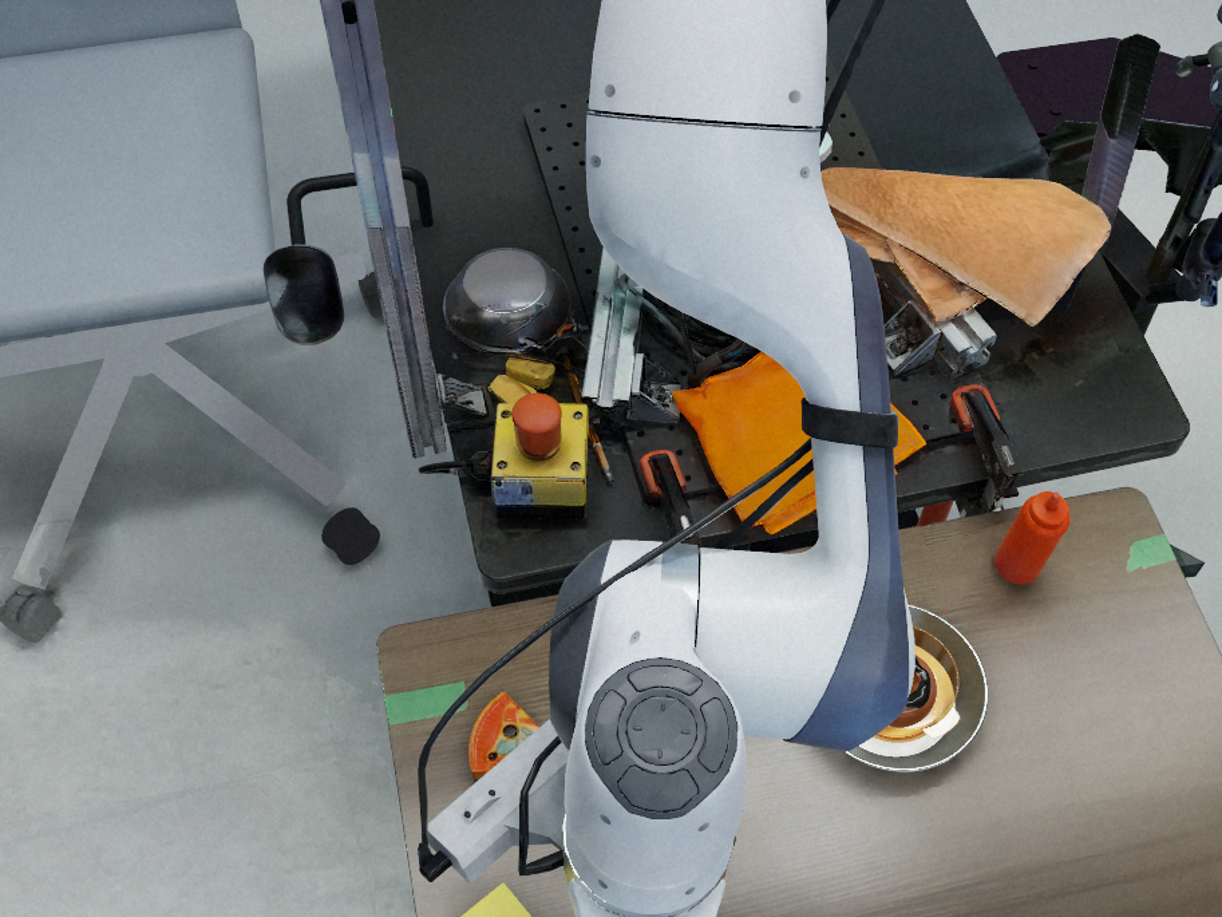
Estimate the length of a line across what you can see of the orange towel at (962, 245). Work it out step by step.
True span ≈ 11.9 cm
Edges: (957, 315), (967, 176)
Span in the image = √((967 - 957)² + (315 - 176)²) = 139 px
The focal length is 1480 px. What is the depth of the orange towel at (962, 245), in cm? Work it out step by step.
Distance = focal length · true span / span in the image = 1480 · 11.9 / 139 = 126.7 cm
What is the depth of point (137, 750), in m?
1.827
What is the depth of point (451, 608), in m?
1.934
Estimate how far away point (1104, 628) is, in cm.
113.9
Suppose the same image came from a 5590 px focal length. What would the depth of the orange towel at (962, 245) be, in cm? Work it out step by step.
Distance = focal length · true span / span in the image = 5590 · 11.9 / 139 = 478.6 cm
